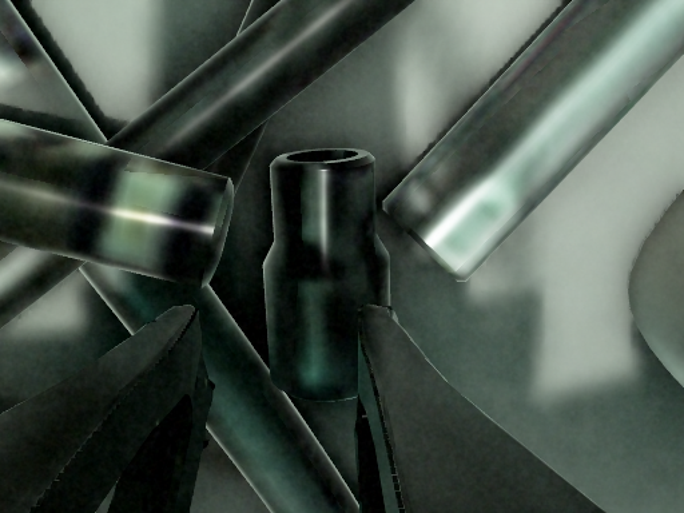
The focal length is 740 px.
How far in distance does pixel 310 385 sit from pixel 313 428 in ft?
0.101

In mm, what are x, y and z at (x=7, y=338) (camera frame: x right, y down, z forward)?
(-58, 14, 127)

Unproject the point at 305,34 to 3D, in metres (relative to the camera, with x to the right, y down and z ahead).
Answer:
(-0.005, -0.028, 0.093)

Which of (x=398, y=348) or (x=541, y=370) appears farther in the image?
(x=541, y=370)

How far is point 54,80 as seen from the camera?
0.345 feet

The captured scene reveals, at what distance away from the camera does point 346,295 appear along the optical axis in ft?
0.384

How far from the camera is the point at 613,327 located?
0.160 meters

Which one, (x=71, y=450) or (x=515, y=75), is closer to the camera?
(x=71, y=450)

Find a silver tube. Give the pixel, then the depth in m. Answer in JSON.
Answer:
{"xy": [505, 143], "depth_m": 0.118}

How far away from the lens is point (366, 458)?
100 mm

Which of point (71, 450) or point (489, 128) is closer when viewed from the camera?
point (71, 450)

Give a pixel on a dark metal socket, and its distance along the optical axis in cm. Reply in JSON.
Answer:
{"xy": [321, 290], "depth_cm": 11.6}

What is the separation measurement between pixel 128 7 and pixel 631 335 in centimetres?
12.2

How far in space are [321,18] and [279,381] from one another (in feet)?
0.201

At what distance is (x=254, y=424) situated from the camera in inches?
5.14

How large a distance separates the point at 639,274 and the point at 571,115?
5.0 centimetres

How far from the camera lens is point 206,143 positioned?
97 millimetres

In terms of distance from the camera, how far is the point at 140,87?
0.118m

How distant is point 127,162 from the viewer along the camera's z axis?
86mm
